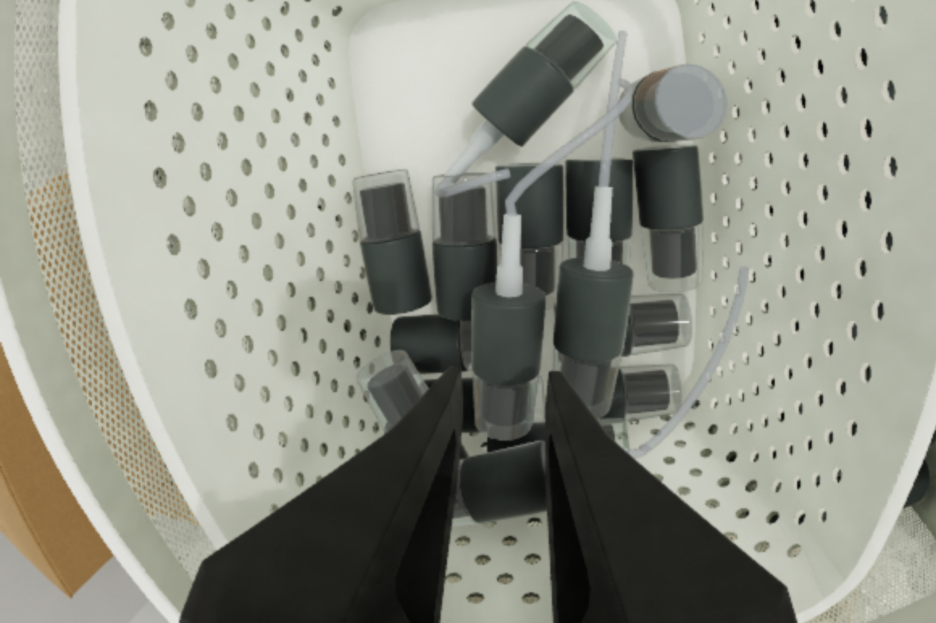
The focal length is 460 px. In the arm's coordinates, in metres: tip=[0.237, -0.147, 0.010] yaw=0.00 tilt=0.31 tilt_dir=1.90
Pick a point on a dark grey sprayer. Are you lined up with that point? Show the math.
Dark grey sprayer: at (499, 373)
Where the gripper would land: (510, 370)
Offset right in the picture ~ -0.003 m
Offset up in the picture ~ -0.001 m
Picture right, in the arm's axes = (cos(yaw), sin(yaw)) = (cos(0.00), sin(0.00)) = (1.000, 0.000)
Picture up, in the arm's axes = (-sin(yaw), cos(yaw)) = (0.000, 1.000)
Move = offset right * picture right + offset up * picture up = -0.003 * (1.000, 0.000) + (-0.001) * (0.000, 1.000) = (-0.003, -0.001) m
New position = tip + move = (0.237, -0.147) + (-0.003, -0.001) = (0.234, -0.148) m
Distance to move = sqrt((-0.003)**2 + (-0.001)**2) = 0.003 m
Lined up (within 0.02 m)? 0.003 < 0.02, so yes
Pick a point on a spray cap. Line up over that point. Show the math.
Spray cap: at (391, 196)
Where the gripper would land: (510, 370)
Offset right in the picture ~ -0.038 m
Offset up in the picture ~ 0.044 m
Picture right, in the arm's axes = (cos(yaw), sin(yaw)) = (cos(0.00), sin(0.00)) = (1.000, 0.000)
Picture up, in the arm's axes = (-sin(yaw), cos(yaw)) = (0.000, 1.000)
Move = offset right * picture right + offset up * picture up = -0.038 * (1.000, 0.000) + 0.044 * (0.000, 1.000) = (-0.038, 0.044) m
New position = tip + move = (0.237, -0.147) + (-0.038, 0.044) = (0.199, -0.103) m
Distance to move = sqrt((-0.038)**2 + 0.044**2) = 0.058 m
Lined up before the move (within 0.02 m)? 0.058 >= 0.02, so no
